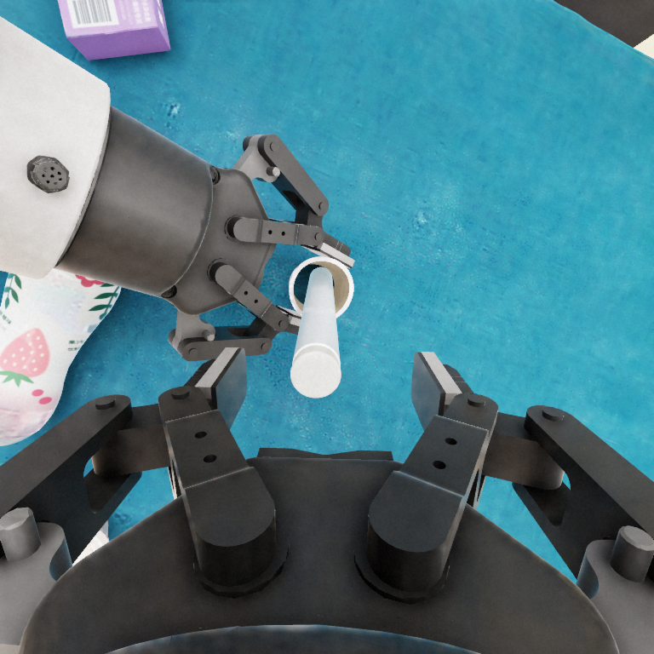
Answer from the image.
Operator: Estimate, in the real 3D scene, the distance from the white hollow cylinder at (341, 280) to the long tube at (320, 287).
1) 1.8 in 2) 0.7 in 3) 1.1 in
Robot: 1) 1.8 in
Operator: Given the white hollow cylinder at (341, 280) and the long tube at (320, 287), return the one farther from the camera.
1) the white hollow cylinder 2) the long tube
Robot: 1) the white hollow cylinder
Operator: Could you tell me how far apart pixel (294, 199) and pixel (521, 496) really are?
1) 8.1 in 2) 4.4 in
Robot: 1) 8.1 in
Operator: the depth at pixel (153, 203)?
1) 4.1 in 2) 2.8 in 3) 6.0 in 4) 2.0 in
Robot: 3) 6.0 in
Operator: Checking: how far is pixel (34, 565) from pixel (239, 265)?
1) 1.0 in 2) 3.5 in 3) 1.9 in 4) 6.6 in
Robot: 4) 6.6 in
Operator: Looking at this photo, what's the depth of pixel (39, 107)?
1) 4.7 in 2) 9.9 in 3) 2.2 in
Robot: 1) 4.7 in
